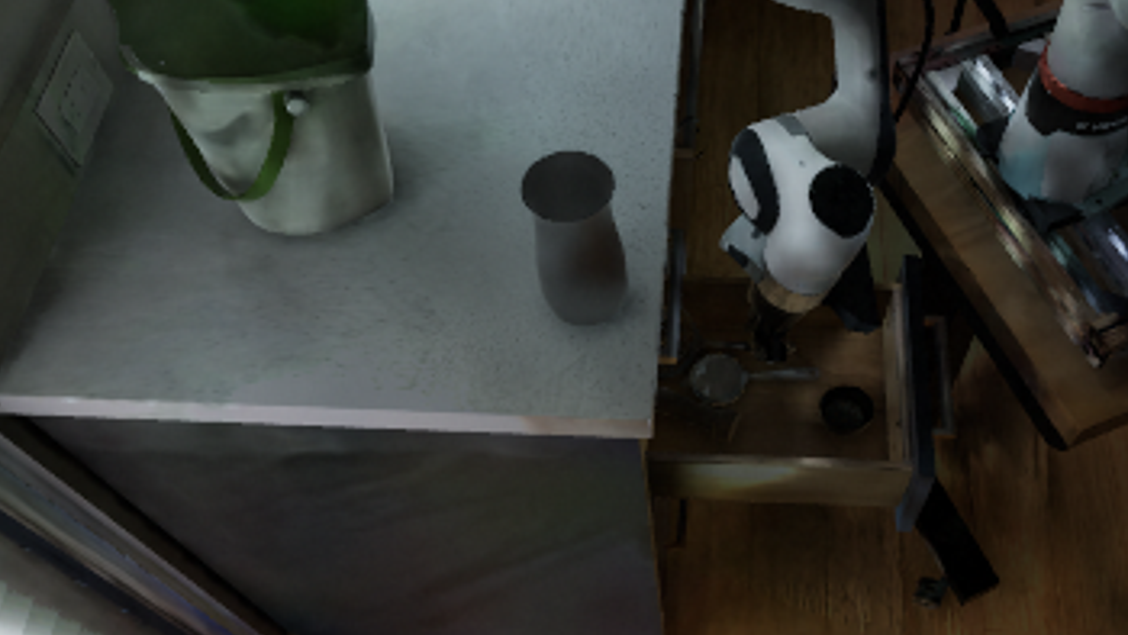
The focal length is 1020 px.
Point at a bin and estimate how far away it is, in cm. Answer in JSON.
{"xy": [223, 20], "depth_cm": 86.6}
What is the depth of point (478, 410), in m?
0.948
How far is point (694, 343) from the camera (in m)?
1.315
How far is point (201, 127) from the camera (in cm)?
89.3
